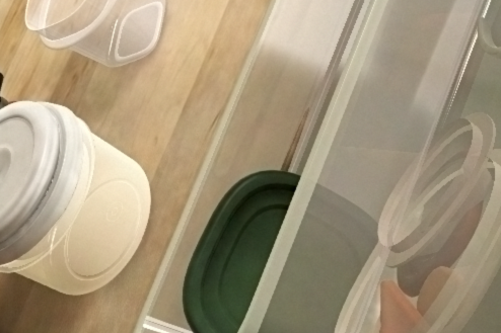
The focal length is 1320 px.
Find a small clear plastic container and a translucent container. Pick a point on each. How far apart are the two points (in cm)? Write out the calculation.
Small clear plastic container: pixel (109, 8), depth: about 74.6 cm
Translucent container: pixel (72, 246), depth: about 68.5 cm
Offset in the image plane: about 13.1 cm
Depth offset = 74.6 - 68.5 = 6.1 cm
Distance = sqrt(offset in the image plane^2 + depth offset^2) = sqrt(13.1^2 + 6.1^2) = 14.5 cm
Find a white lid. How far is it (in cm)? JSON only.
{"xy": [0, 184], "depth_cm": 68.4}
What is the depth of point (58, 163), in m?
0.671
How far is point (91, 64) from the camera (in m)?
0.829
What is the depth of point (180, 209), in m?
0.702
